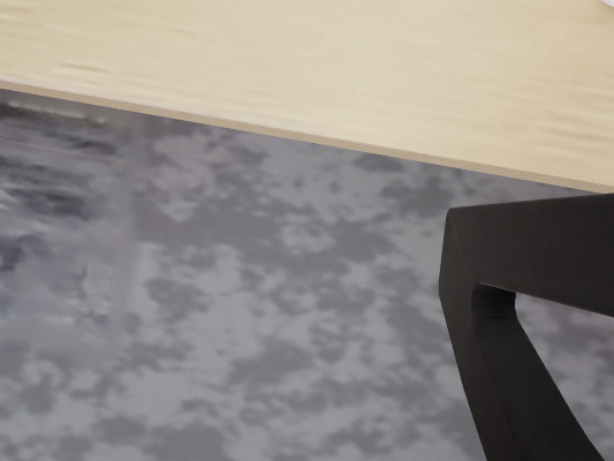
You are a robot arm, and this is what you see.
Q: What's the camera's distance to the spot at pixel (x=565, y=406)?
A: approximately 0.065 meters
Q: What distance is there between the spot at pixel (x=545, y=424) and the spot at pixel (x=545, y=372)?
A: approximately 0.007 meters
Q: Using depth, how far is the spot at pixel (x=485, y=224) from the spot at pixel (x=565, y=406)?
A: approximately 0.022 meters
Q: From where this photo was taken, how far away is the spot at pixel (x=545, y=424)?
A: approximately 0.064 meters
